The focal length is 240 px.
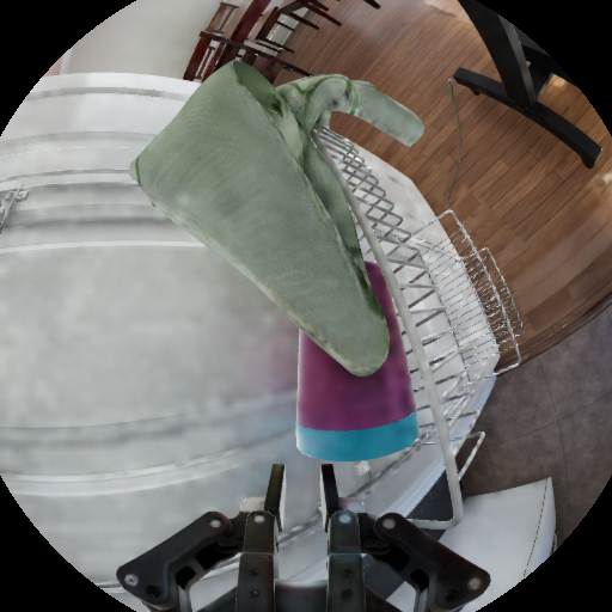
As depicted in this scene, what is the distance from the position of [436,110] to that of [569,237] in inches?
29.50

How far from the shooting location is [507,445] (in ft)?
1.847

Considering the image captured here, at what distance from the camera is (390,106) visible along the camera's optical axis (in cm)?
11.9

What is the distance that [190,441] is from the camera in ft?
0.431

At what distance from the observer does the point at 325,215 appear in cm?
8.0

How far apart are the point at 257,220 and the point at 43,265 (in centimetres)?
18.2

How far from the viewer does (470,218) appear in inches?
27.58

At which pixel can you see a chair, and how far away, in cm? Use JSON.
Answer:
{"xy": [269, 63], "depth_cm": 98.9}

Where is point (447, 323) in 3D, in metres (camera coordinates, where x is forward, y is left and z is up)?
(0.418, -0.279, -0.034)

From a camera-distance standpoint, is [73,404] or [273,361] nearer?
[73,404]

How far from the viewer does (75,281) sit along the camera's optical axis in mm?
118

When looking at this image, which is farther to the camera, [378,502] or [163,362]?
[378,502]

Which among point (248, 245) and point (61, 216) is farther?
point (61, 216)

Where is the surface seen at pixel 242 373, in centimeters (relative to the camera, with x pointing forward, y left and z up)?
(16.9, 4.7, -5.0)

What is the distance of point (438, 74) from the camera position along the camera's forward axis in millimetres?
624

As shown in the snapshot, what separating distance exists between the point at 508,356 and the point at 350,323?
0.876m

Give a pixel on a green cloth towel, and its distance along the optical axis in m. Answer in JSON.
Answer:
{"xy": [294, 215], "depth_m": 0.082}

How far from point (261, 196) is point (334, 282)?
0.042 metres

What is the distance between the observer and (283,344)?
20.0cm
